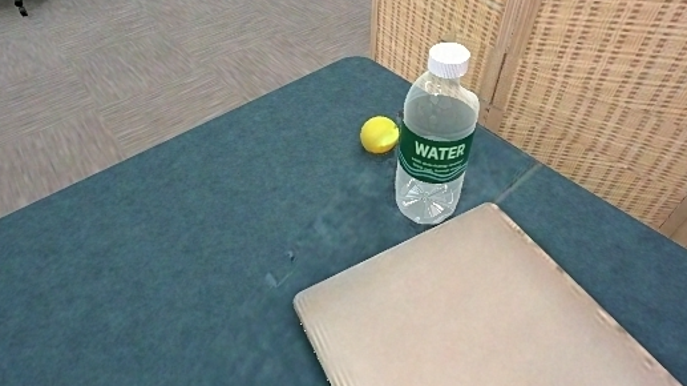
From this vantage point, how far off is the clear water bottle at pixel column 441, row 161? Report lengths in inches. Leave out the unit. 14.0
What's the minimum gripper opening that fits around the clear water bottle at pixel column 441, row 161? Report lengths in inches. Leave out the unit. 2.4
